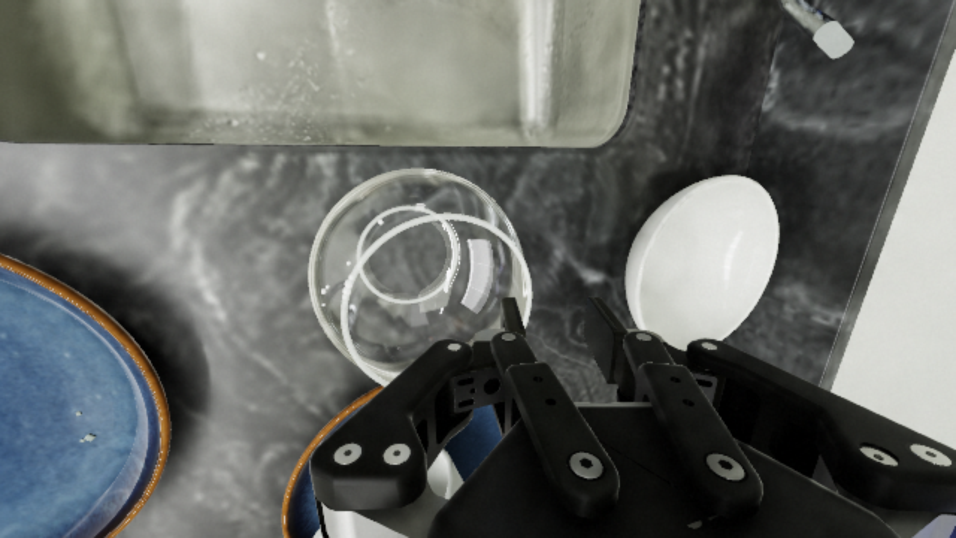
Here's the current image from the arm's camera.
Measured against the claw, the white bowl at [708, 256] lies right.
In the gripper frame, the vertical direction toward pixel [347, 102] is up.
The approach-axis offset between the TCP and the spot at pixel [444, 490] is 0.08 m.
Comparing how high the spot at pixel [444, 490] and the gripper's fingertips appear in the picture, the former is lower.
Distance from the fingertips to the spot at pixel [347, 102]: 0.28 m.
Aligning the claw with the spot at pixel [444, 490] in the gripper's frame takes 0.06 m to the left and 0.19 m down.
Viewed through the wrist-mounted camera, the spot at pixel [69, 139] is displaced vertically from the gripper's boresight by 0.08 m up.
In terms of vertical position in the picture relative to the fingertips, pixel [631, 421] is further down.
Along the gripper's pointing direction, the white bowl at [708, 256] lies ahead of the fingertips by 0.17 m.
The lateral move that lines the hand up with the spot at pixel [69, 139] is 0.28 m to the left.
